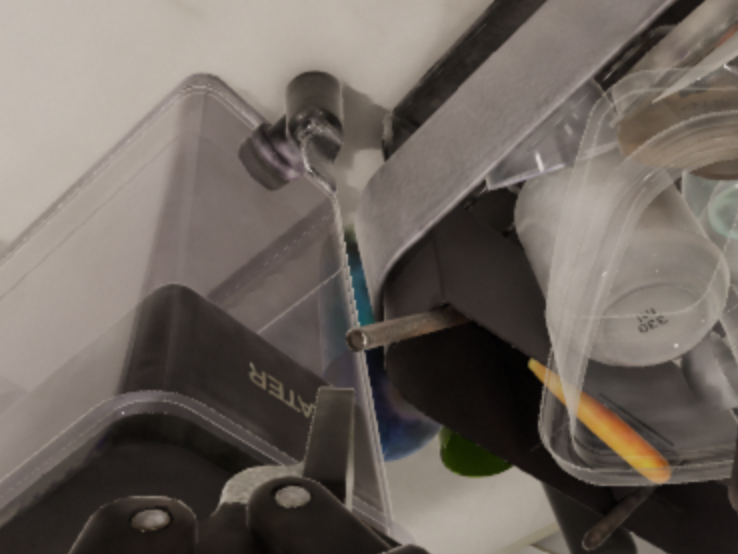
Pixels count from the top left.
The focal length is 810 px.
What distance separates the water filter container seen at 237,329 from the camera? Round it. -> It's roughly 29 cm from the lens.
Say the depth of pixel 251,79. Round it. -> Close to 43 cm.
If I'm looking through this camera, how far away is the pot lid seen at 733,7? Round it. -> Around 26 cm.
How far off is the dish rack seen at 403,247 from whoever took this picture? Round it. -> It's 35 cm away.
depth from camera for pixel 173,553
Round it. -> About 10 cm from the camera.
